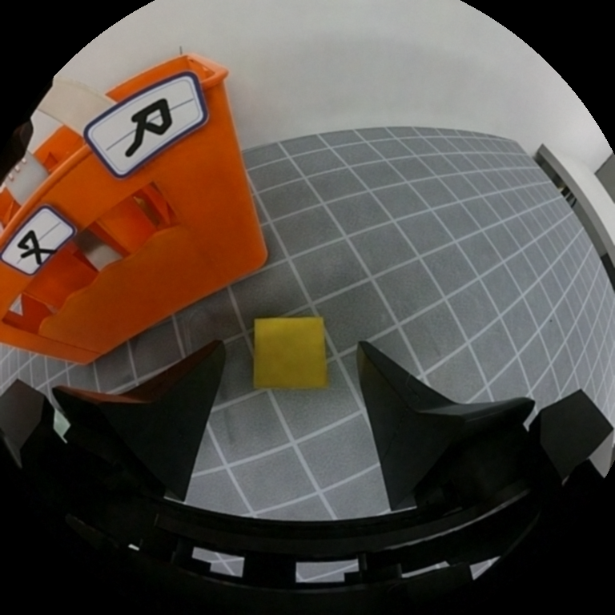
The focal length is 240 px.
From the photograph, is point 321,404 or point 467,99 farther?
point 467,99

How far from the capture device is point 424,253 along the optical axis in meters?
0.172

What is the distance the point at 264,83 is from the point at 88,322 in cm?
24.0

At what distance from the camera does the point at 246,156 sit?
20.9 centimetres

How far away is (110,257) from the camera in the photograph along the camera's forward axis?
11.0 cm

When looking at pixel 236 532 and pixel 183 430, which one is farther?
pixel 183 430

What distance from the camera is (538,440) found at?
0.084 ft

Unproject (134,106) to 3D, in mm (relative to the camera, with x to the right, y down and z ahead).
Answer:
(-48, -56, 36)

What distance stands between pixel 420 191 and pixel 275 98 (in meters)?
0.172

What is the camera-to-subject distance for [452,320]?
154 mm

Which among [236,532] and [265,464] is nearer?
[236,532]

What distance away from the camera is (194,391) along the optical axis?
79mm

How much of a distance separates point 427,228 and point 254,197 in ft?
0.506

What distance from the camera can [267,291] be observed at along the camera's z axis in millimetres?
161

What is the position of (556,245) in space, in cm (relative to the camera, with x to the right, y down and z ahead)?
(34.5, -8.6, 18.7)

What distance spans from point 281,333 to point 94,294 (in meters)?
0.104

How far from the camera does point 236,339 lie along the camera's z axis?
0.492 feet
